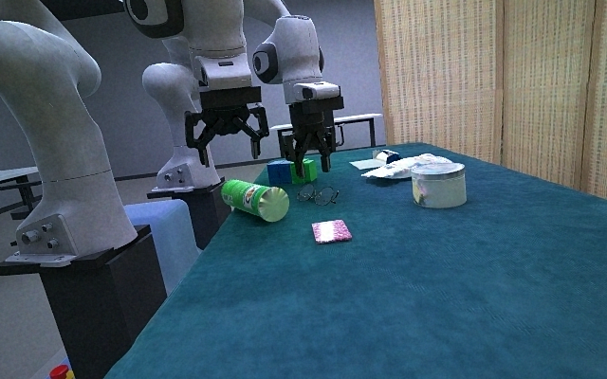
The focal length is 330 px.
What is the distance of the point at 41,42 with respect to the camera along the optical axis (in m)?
0.492

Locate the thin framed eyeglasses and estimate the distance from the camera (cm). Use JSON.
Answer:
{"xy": [324, 193], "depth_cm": 76.4}

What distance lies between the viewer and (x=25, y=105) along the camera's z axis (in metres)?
0.514

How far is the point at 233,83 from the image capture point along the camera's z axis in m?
0.477

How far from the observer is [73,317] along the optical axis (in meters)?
0.619

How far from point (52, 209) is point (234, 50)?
42.0 cm

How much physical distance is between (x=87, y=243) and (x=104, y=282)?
7.5cm

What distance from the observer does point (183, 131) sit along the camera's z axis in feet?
3.413

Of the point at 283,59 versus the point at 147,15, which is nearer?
the point at 147,15

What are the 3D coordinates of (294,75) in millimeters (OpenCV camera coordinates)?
(-19, -238, 697)

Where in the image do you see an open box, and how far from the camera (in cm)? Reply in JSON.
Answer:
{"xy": [395, 155], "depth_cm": 107.9}

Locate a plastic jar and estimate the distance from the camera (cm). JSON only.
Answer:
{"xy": [451, 189], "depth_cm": 62.9}

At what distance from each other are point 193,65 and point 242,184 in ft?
1.030

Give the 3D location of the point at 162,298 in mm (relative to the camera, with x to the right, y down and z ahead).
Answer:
(-309, 240, 733)

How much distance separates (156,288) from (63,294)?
163mm

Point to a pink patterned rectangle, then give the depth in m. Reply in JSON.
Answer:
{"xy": [337, 232], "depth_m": 0.568}

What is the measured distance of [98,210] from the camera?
601 mm

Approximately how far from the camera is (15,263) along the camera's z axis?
1.939 feet

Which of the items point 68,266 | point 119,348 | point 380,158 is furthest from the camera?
point 380,158

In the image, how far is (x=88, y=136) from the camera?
1.927 ft

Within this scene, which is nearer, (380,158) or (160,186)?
(160,186)

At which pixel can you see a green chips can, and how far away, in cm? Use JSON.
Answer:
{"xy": [249, 197], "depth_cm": 69.9}
